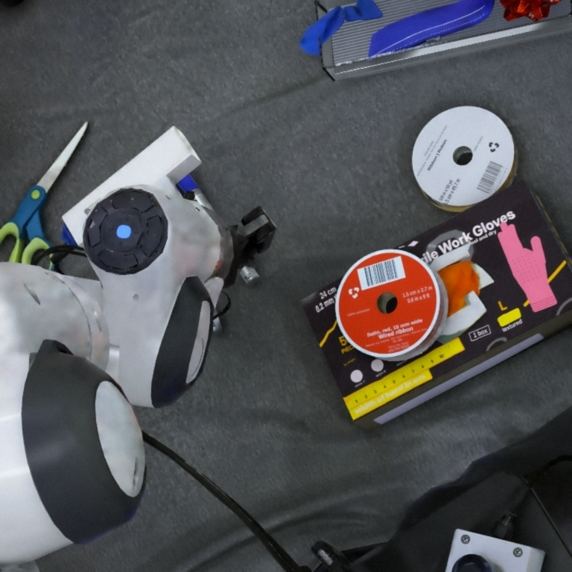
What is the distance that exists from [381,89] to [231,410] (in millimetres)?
353

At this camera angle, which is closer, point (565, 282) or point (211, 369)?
point (565, 282)

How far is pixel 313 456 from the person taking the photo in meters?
1.557

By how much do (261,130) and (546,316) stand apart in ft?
1.227

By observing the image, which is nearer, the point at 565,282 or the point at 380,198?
the point at 565,282

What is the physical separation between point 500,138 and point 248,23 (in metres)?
0.312

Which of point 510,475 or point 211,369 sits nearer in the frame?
point 510,475

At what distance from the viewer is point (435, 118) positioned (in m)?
1.566

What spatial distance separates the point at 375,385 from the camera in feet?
4.889

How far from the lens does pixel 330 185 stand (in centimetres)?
161.3

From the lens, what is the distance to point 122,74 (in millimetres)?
1724

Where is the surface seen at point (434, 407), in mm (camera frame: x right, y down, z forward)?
(140, 115, 1524)

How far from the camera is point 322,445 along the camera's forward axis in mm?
1556

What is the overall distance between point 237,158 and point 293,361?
0.736 feet

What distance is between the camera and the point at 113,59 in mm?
1733

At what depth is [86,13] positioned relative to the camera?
175.6cm

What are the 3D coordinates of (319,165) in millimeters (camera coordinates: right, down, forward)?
(34, -120, 1619)
